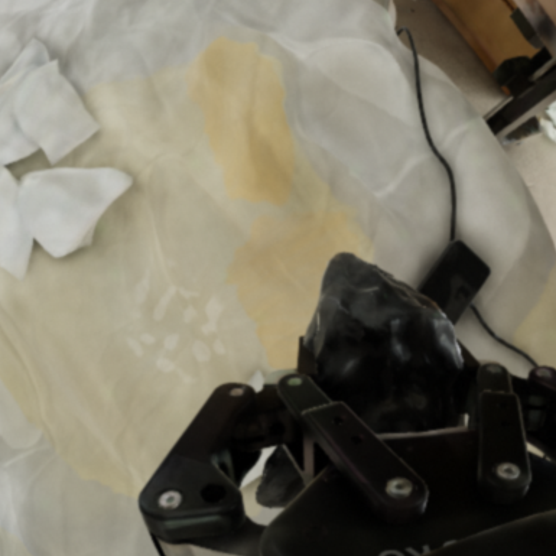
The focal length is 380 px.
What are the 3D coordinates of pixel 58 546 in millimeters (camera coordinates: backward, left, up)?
(-263, 228, -262)

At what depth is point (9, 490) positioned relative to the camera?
0.29 metres

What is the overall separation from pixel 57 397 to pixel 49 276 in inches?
5.29

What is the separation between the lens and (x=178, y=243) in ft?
0.96

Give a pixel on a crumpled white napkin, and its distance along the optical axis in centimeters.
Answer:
(61, 220), 29.6 centimeters

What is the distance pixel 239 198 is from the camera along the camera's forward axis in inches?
13.11

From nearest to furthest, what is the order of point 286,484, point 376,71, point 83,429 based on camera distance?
point 286,484 → point 376,71 → point 83,429

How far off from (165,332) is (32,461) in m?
0.22

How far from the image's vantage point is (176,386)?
31.8cm

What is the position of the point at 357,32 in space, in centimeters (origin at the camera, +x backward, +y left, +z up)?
(-31.6, -7.4, 24.8)

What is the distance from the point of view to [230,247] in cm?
29.2

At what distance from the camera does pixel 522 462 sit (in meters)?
0.06

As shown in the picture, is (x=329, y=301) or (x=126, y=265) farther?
(x=126, y=265)

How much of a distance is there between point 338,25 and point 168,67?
0.19 metres

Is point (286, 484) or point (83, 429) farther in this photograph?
point (83, 429)

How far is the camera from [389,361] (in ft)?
0.42

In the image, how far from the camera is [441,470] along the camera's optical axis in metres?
0.07

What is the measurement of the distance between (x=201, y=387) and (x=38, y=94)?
1.101ft
